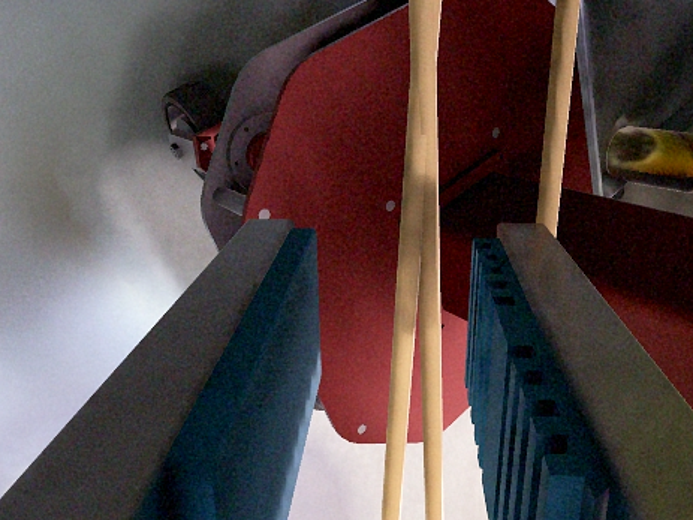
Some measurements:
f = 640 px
Operator: How far away is the spot at pixel 391,505 from the hand's fingertips? Tell me briefly.
Robot: About 41 millimeters straight-line.
Operator: As viewed from the wrist camera, by how much is the spot at pixel 554,102 above or below the gripper's line? Tell me briefly.
Robot: 24 millimeters up in the wrist view.
Operator: What's the range from the camera to the spot at pixel 554,102? Tell me briefly.
Robot: Maybe 89 millimeters.
Operator: If the hand keeps moving straight where it points, how far until the fingertips are level with the spot at pixel 553,216? Tell me briefly.
Robot: About 17 millimeters.
Operator: How should I move — left/right, up/down — so the gripper aims at the spot at pixel 553,216? Tell me briefly.
Robot: Slide 23 millimeters to the right and 7 millimeters up.
Operator: Left or right: which way must the jaws travel to line up with the spot at pixel 554,102? Tell me briefly.
Robot: That's right.
